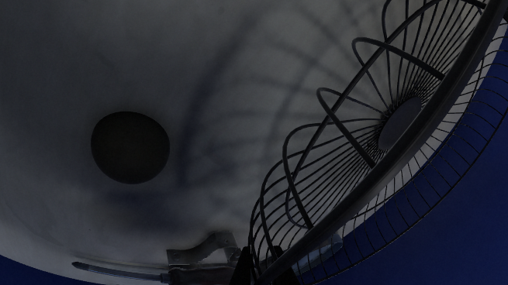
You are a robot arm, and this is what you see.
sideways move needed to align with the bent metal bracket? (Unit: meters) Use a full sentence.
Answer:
The lateral shift required before the jaws line up with the bent metal bracket is 0.056 m left.
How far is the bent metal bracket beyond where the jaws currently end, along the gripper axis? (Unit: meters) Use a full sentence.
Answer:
In the gripper's forward direction, the gap from the tips to the bent metal bracket measures 0.038 m.
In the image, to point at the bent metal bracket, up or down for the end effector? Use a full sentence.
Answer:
The gripper, to aim squarely at the bent metal bracket, must move in the image down.
